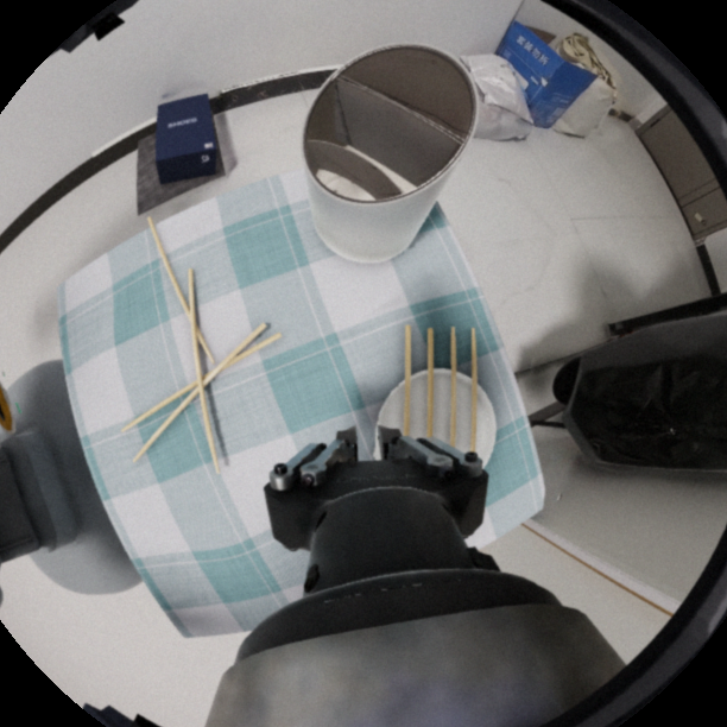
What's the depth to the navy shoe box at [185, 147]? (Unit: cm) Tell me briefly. Around 58 centimetres.
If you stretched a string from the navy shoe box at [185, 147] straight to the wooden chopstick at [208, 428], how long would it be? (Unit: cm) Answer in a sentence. My estimate is 80 centimetres.
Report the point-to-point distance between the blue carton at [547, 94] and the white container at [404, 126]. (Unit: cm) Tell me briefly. About 121 centimetres.
